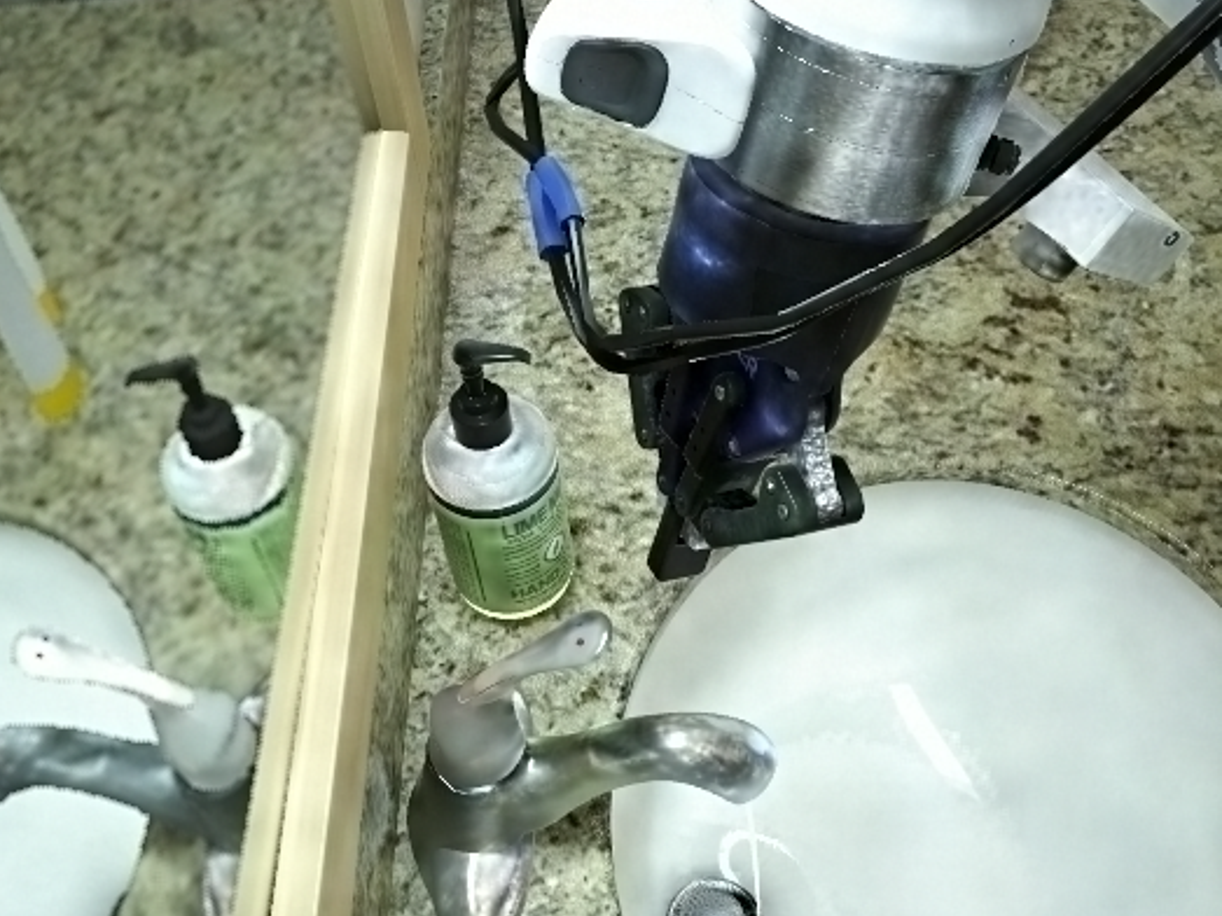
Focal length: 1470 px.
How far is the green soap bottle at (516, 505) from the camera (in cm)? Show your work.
Real span ≈ 6.6 cm
Endpoints: (436, 521), (564, 497)
Apparent span = sqrt((564 - 436)^2 + (521 - 497)^2) = 130 px
Distance = focal length * real span / apparent span = 1470 * 6.6 / 130 = 74.6 cm
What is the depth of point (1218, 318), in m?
0.85
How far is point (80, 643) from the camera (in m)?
0.41
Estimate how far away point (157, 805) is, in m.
0.46
